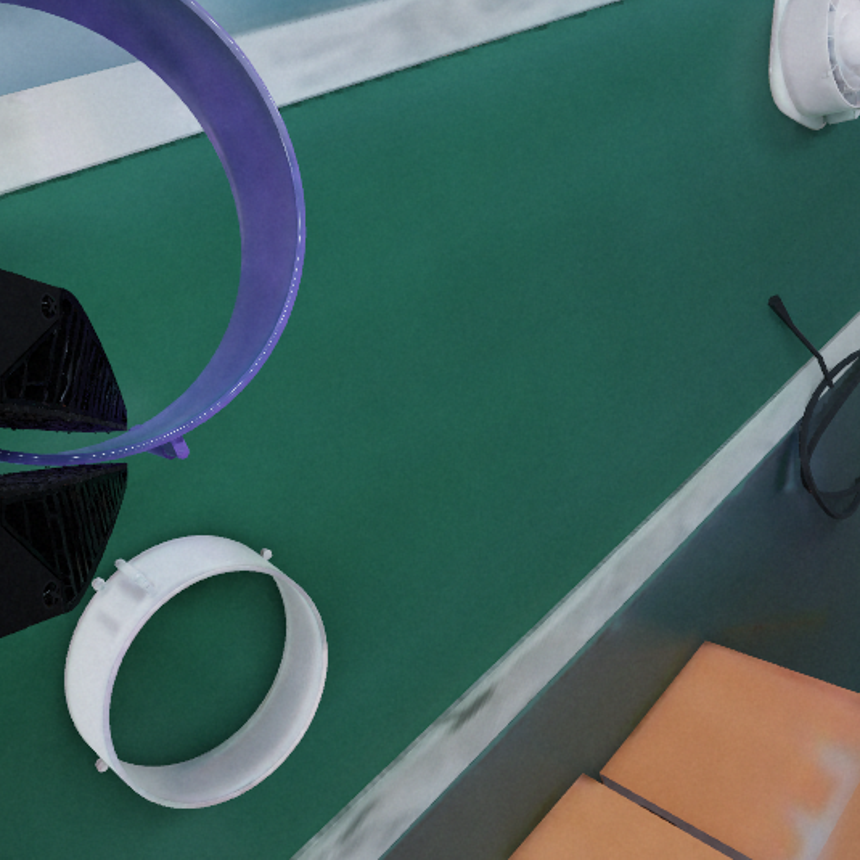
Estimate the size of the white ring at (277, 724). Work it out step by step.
Actual span: about 13.2 cm
Edges: (74, 630), (314, 710)
Apparent span = sqrt((314 - 74)^2 + (710 - 630)^2) = 253 px
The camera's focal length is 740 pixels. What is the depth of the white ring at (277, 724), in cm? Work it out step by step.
Distance from the camera = focal length * actual span / apparent span = 740 * 13.2 / 253 = 38.6 cm
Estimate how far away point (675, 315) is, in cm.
65.4
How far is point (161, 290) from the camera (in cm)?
38.0
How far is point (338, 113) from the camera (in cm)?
43.5
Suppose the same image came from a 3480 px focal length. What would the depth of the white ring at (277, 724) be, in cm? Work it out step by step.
Distance from the camera = focal length * actual span / apparent span = 3480 * 13.2 / 253 = 181.6 cm
